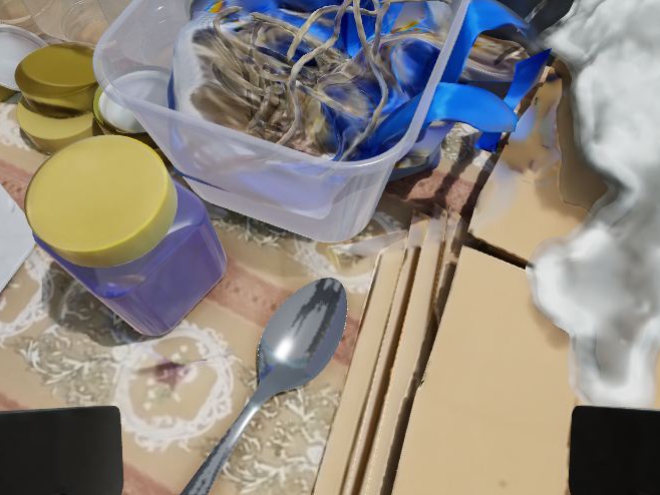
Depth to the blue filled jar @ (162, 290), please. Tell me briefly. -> Depth: 21.9 cm.
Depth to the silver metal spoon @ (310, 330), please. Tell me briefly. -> Depth: 25.4 cm.
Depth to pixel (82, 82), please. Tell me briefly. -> Depth: 29.4 cm.
